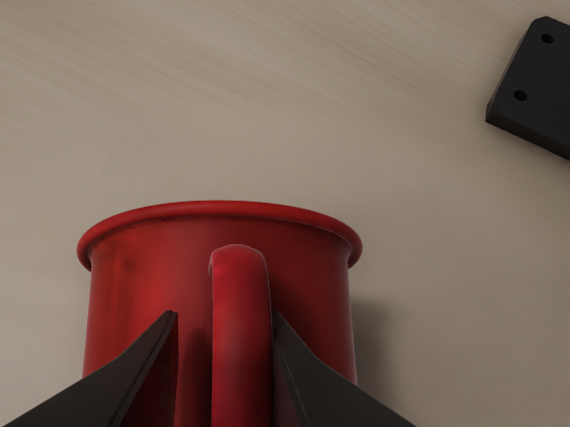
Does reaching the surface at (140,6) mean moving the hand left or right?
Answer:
Left, as far as I can tell.
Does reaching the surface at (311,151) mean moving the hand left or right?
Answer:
Right, as far as I can tell.
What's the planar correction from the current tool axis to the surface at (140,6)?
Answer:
The gripper should go 4.6 centimeters left and 11.1 centimeters up.
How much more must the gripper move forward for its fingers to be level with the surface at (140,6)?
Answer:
About 17.3 centimeters along the axis.
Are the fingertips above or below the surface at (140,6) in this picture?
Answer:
The fingertips appear below the surface at (140,6) in the picture.
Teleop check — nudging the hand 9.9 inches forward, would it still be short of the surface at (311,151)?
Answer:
nope
